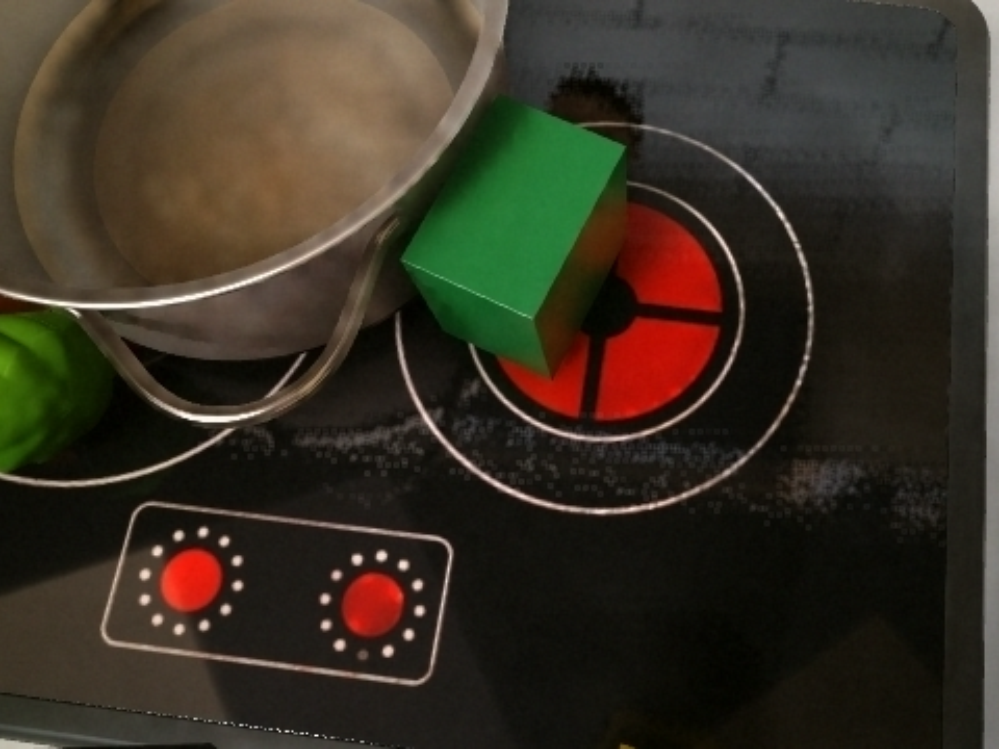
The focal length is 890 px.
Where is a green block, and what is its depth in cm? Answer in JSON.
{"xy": [500, 277], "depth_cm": 15.6}
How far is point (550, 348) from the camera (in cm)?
17.5
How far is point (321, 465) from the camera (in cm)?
18.6
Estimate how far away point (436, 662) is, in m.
0.174
